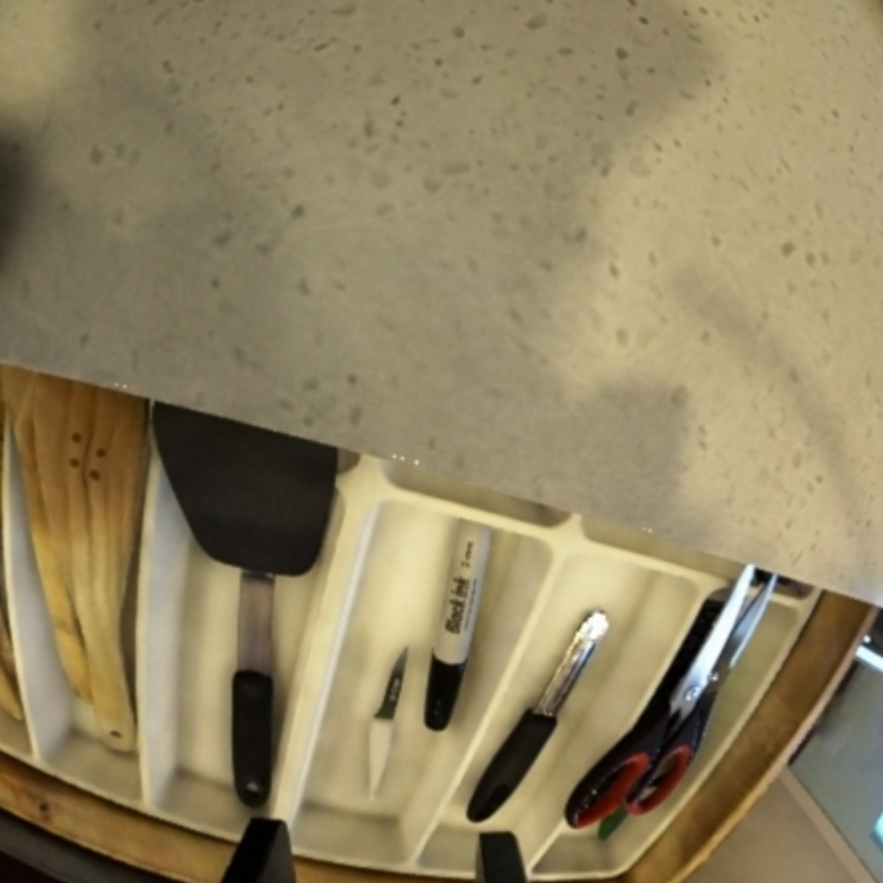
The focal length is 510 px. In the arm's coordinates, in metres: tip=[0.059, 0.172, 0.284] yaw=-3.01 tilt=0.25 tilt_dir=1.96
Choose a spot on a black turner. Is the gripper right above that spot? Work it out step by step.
Black turner: pixel (240, 502)
Going straight down, the gripper lands at: (389, 513)
Offset right in the image ≈ -0.068 m
Offset up in the image ≈ 0.019 m
Image right, in the arm's axes = (cos(yaw), sin(yaw)) = (cos(-3.01), sin(-3.01)) = (-0.991, -0.131)
Image up, in the arm's axes = (-sin(yaw), cos(yaw)) = (0.131, -0.991)
Move = offset right · image right + offset up · image up = -0.068 · (-0.991, -0.131) + 0.019 · (0.131, -0.991) = (0.070, -0.010) m
Target = tip + move = (0.059, 0.172) + (0.070, -0.010) = (0.129, 0.162) m
Distance to move = √(0.070² + (-0.010)²) = 0.071 m
Lined up (within 0.02 m)? 0.071 ≥ 0.02, so no
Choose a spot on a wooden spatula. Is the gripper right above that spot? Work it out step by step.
Wooden spatula: pixel (98, 434)
Going straight down, the gripper lands at: (389, 513)
Offset right in the image ≈ -0.129 m
Offset up in the image ≈ 0.057 m
Image right, in the arm's axes = (cos(yaw), sin(yaw)) = (cos(-3.01), sin(-3.01)) = (-0.991, -0.131)
Image up, in the arm's axes = (-sin(yaw), cos(yaw)) = (0.131, -0.991)
Move = offset right · image right + offset up · image up = -0.129 · (-0.991, -0.131) + 0.057 · (0.131, -0.991) = (0.135, -0.040) m
Target = tip + move = (0.059, 0.172) + (0.135, -0.040) = (0.194, 0.132) m
Distance to move = √(0.135² + (-0.040)²) = 0.141 m
Lined up (within 0.02 m)? 0.141 ≥ 0.02, so no
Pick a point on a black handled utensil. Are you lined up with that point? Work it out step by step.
Black handled utensil: pixel (514, 760)
Going straight down, the gripper lands at: (389, 513)
Offset right in the image ≈ 0.075 m
Offset up in the image ≈ -0.168 m
Image right, in the arm's axes = (cos(yaw), sin(yaw)) = (cos(-3.01), sin(-3.01)) = (-0.991, -0.131)
Image up, in the arm's axes = (-sin(yaw), cos(yaw)) = (0.131, -0.991)
Move = offset right · image right + offset up · image up = 0.075 · (-0.991, -0.131) + (-0.168) · (0.131, -0.991) = (-0.096, 0.157) m
Target = tip + move = (0.059, 0.172) + (-0.096, 0.157) = (-0.037, 0.329) m
Distance to move = √((-0.096)² + 0.157²) = 0.184 m
Lined up (within 0.02 m)? 0.184 ≥ 0.02, so no
